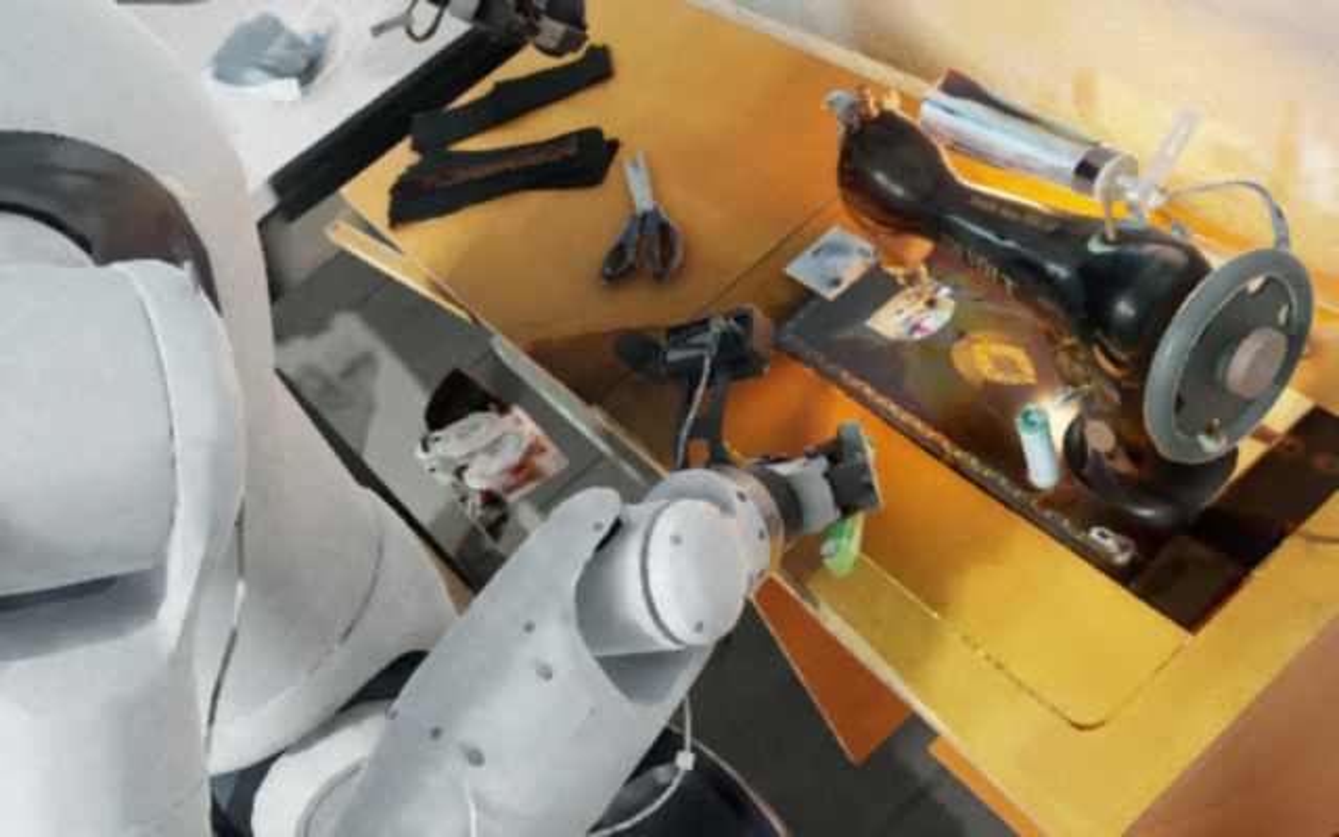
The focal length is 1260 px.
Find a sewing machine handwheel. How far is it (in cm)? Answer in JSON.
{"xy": [1235, 352], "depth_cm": 67.5}
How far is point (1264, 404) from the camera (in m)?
0.723
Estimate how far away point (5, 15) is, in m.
0.519
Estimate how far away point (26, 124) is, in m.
0.491
